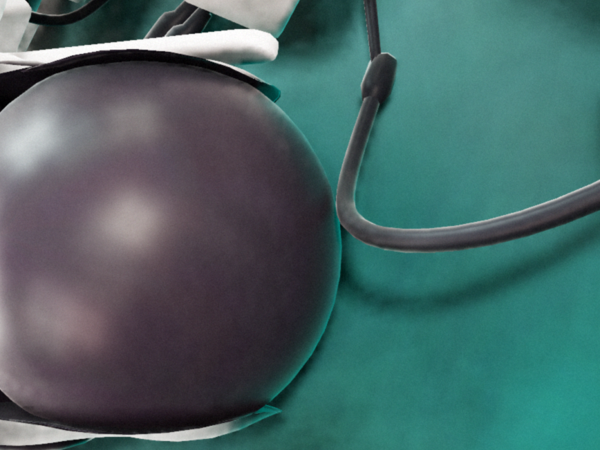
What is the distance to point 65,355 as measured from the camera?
0.539 feet

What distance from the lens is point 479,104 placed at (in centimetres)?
21.4

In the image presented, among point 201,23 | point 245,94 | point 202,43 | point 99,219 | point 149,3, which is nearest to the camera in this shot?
point 99,219

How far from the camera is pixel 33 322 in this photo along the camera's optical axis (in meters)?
0.163

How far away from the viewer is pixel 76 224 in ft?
0.524

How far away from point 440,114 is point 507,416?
0.268 feet

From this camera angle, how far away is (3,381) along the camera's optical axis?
7.02 inches

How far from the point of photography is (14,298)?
0.164m

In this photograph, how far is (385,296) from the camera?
216 millimetres

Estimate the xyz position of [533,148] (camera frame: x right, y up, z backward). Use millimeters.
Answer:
(56, 18, -199)

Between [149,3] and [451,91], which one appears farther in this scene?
[149,3]

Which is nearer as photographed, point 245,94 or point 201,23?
point 245,94

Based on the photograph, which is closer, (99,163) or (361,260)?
(99,163)

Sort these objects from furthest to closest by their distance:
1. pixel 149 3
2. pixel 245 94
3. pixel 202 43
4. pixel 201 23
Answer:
pixel 149 3 > pixel 201 23 > pixel 202 43 > pixel 245 94

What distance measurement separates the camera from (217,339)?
167 millimetres

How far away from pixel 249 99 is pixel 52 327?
0.066m

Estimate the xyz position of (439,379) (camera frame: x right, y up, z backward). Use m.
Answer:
(0.033, -0.037, -0.198)

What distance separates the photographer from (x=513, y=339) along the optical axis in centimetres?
18.8

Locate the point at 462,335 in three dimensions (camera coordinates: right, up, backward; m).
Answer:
(0.039, -0.026, -0.197)

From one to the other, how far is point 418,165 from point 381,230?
0.061 metres

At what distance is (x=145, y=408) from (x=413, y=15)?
0.445ft

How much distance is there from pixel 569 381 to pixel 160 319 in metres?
0.088

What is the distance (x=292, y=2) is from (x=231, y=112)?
0.072 metres
